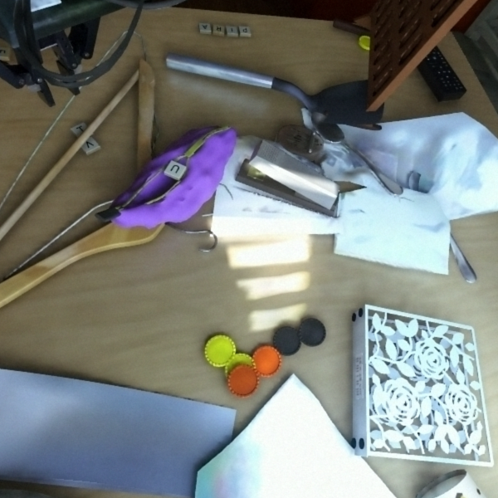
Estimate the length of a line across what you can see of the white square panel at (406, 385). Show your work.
True span: about 15.7 cm
Opposite edges: (352, 385), (482, 385)
Apparent span = 482 - 352 = 130 px
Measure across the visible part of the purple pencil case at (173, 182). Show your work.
True span: about 7.8 cm
Opposite edges: (152, 160), (199, 208)
Apparent span = sqrt((199 - 152)^2 + (208 - 160)^2) = 67 px
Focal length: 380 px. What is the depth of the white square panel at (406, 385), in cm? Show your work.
Depth = focal length * true span / apparent span = 380 * 15.7 / 130 = 45.9 cm
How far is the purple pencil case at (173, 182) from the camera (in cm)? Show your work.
Depth = focal length * true span / apparent span = 380 * 7.8 / 67 = 44.2 cm
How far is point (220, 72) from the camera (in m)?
0.570
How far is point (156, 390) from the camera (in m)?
0.386
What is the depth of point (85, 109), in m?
0.510
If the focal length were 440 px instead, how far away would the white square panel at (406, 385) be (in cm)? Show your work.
Depth = focal length * true span / apparent span = 440 * 15.7 / 130 = 53.1 cm
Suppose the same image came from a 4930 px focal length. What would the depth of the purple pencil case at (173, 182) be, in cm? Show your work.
Depth = focal length * true span / apparent span = 4930 * 7.8 / 67 = 573.9 cm
